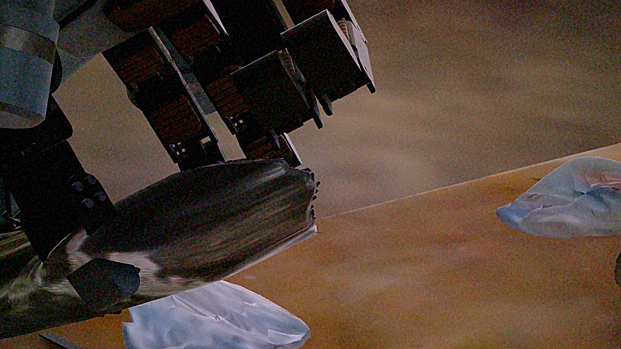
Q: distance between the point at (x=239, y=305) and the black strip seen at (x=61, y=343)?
Roughly 94 mm in a straight line.
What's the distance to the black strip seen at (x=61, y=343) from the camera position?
Estimated at 1118 mm.
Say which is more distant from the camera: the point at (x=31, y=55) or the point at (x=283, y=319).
The point at (x=283, y=319) is the farther one.
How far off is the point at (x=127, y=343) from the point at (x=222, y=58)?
Best guess: 190 mm.
